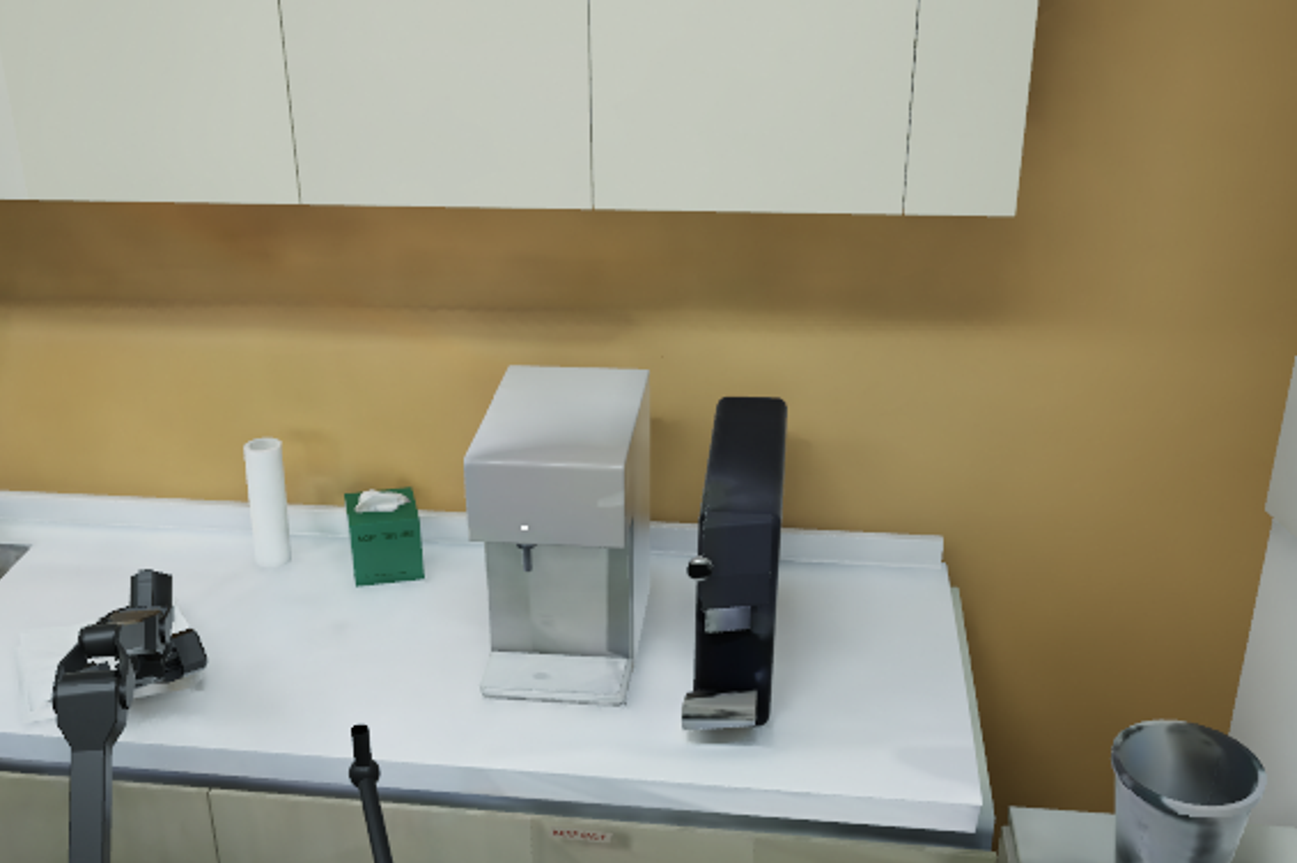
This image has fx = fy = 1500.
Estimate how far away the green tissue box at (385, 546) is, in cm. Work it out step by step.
True size ≈ 15.2 cm
Edge pixels: (379, 491), (390, 582)
Size in pixels = √((390 - 379)² + (582 - 491)²) = 92 px
Depth = focal length · true size / size in pixels = 1500 · 15.2 / 92 = 247.8 cm
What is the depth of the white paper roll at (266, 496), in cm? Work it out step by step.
True size ≈ 21.8 cm
Edge pixels: (261, 438), (273, 566)
Size in pixels = √((273 - 261)² + (566 - 438)²) = 129 px
Depth = focal length · true size / size in pixels = 1500 · 21.8 / 129 = 253.5 cm
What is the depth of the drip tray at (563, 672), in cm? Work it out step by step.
True size ≈ 20.4 cm
Edge pixels: (484, 669), (624, 676)
Size in pixels = √((624 - 484)² + (676 - 669)²) = 140 px
Depth = focal length · true size / size in pixels = 1500 · 20.4 / 140 = 218.6 cm
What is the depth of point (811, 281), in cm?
228.5
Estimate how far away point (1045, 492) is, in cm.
237.8
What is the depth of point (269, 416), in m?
2.54
